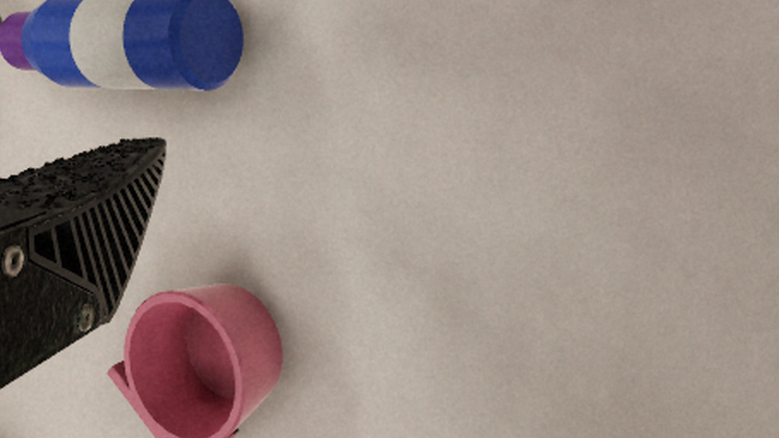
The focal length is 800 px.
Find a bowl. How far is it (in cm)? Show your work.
Pixel: (220, 346)
Edge pixels: (134, 410), (267, 310)
Apparent size = √((267 - 134)² + (410 - 310)²) = 166 px
Actual size ≈ 4.7 cm
Depth = focal length × actual size / apparent size = 800 × 4.7 / 166 = 22.7 cm
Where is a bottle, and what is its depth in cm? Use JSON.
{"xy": [186, 35], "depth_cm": 20.3}
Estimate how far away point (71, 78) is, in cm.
22.5
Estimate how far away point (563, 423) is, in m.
0.192
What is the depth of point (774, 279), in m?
0.168
